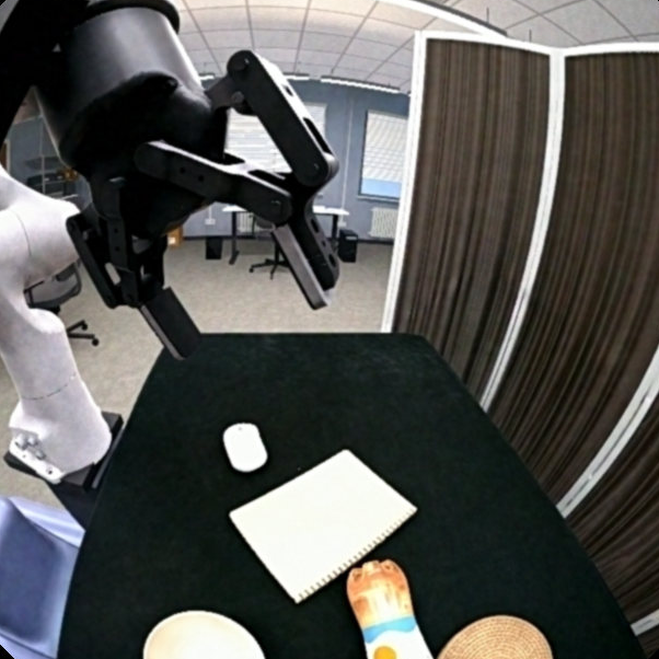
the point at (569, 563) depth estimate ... 27.9 centimetres.
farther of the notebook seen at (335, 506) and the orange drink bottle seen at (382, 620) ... The notebook.
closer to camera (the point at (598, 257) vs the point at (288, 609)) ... The point at (288, 609).
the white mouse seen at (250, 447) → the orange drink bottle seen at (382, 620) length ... 31.2 centimetres.
